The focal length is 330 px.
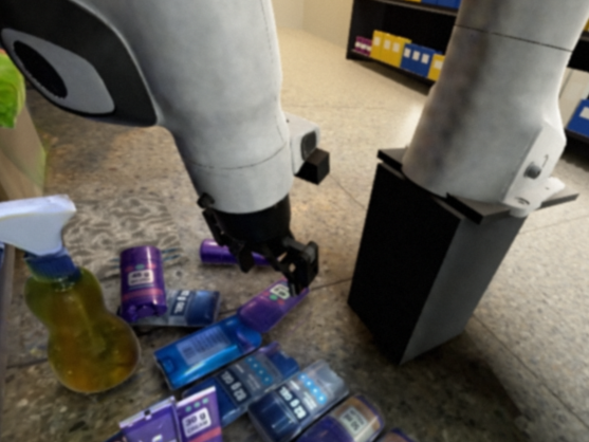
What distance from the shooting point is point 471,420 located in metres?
0.354

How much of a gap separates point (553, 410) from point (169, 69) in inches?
22.53

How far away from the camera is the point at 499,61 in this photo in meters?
0.278

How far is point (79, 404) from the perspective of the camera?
38.6 centimetres

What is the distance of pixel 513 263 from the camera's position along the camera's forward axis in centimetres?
65.1

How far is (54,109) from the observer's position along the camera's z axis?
112.1 centimetres

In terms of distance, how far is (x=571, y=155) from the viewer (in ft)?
4.609

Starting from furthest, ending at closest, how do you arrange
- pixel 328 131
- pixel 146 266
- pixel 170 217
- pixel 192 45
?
1. pixel 328 131
2. pixel 170 217
3. pixel 146 266
4. pixel 192 45

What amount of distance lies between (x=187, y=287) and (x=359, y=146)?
2.673 ft

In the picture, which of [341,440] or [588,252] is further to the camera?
[588,252]

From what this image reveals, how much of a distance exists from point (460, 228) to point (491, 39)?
0.162m

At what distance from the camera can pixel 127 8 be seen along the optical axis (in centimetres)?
21.3

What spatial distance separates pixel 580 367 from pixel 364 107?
1400mm

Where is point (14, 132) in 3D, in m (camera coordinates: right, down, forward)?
(-0.437, -0.125, 0.684)

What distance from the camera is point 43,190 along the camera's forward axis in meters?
0.758

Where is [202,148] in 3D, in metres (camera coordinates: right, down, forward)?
(-0.057, -0.045, 0.262)

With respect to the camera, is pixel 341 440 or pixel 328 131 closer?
pixel 341 440
